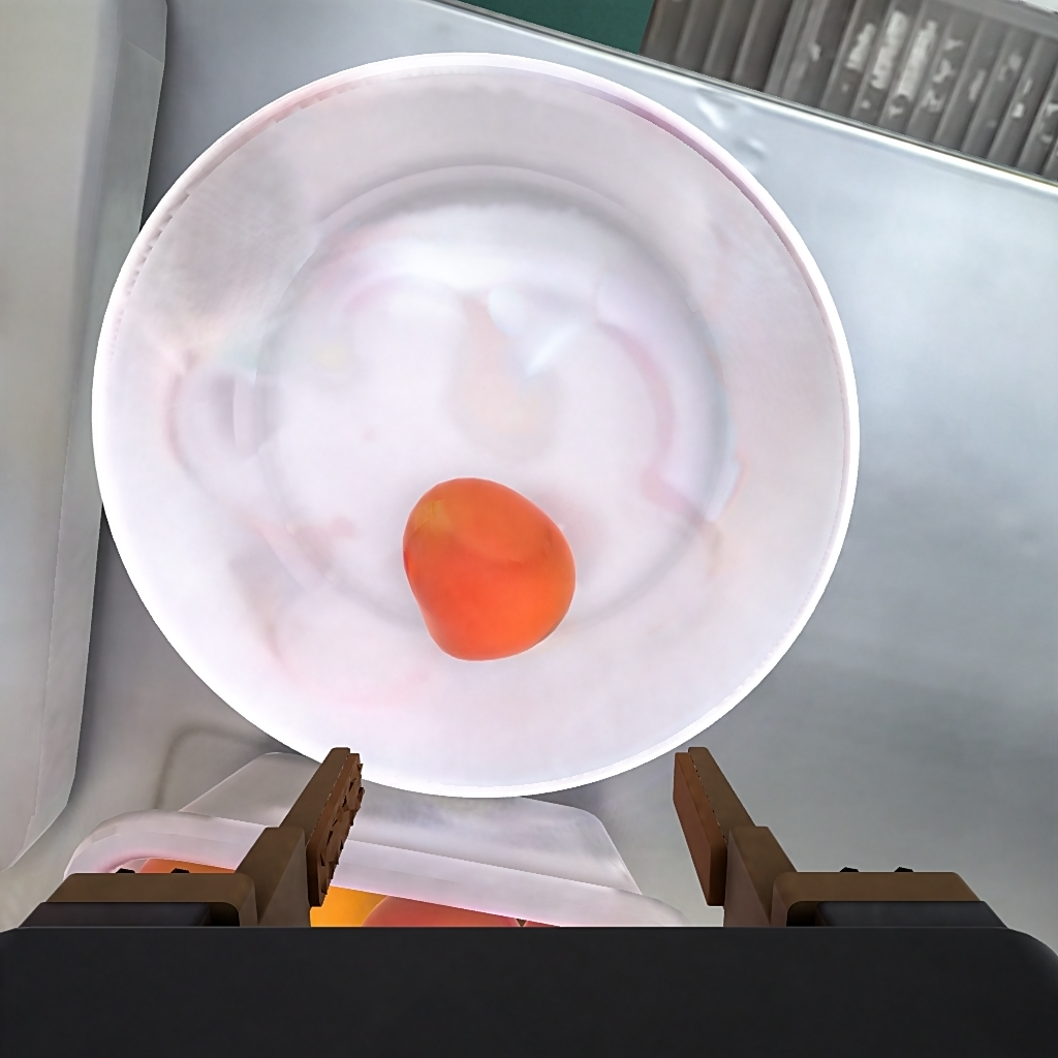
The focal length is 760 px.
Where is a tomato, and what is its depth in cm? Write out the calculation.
Pixel: (467, 558)
Edge pixels: (454, 479), (524, 651)
Size in the image = sqrt((524 - 454)**2 + (651 - 479)**2) = 186 px
Physical size ~ 5.7 cm
Depth = focal length * physical size / size in the image = 760 * 5.7 / 186 = 23.3 cm
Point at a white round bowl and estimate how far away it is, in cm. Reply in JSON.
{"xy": [237, 341], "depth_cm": 22.9}
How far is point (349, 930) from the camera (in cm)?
9.3
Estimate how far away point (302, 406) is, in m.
0.256
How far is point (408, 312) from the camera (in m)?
0.247
